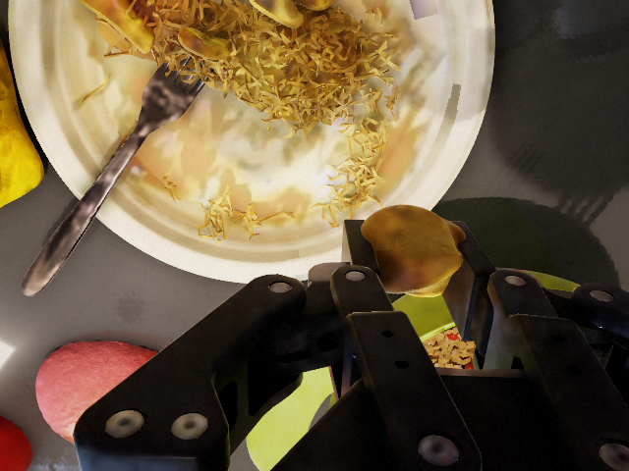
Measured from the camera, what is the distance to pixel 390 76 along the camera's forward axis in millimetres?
263

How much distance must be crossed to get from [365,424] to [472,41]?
0.210 meters

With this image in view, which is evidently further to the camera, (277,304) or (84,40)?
(84,40)

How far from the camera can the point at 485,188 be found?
292 mm

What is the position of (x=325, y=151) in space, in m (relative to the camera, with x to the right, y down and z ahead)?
(0.006, -0.045, 0.278)

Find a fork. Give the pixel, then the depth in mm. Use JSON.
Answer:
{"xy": [156, 91], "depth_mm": 257}

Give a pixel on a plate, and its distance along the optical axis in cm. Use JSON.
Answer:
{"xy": [215, 143], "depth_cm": 27.4}

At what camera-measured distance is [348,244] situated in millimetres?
147

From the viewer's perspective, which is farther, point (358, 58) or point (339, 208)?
point (339, 208)

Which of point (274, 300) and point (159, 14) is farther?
point (159, 14)

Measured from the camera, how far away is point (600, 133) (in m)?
0.282

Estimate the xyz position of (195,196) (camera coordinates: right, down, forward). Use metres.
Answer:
(-0.066, -0.022, 0.286)

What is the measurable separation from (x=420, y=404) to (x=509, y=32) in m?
0.238

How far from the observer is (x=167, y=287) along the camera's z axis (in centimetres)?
31.0

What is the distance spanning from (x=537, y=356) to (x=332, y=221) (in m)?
0.201

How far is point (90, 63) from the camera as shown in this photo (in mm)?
254

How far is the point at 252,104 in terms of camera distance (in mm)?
264

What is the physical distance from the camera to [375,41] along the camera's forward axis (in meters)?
0.253
